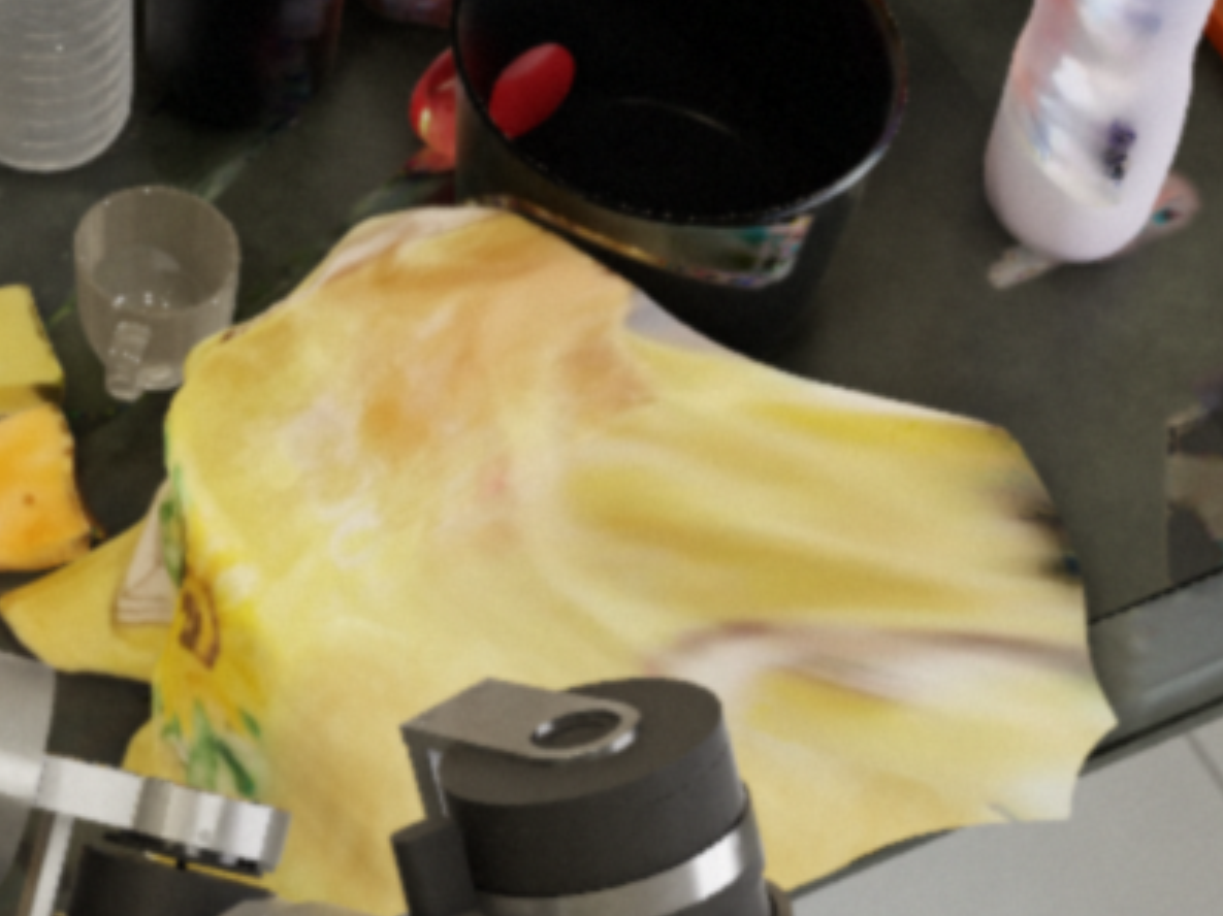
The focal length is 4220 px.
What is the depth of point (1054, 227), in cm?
207.2
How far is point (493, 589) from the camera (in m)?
1.81
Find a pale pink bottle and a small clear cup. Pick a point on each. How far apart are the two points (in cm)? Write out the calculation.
Pale pink bottle: at (1113, 146), depth ≈ 202.3 cm
Small clear cup: at (153, 236), depth ≈ 201.6 cm
Offset across the image ≈ 46.2 cm
Depth offset = 202.3 − 201.6 = 0.7 cm
Total distance = √(offset across the image² + depth offset²) = √(46.2² + 0.7²) = 46.2 cm
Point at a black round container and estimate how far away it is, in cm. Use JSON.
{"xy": [726, 88], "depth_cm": 210.8}
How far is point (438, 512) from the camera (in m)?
1.82
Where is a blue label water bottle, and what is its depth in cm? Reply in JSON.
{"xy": [51, 23], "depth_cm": 198.0}
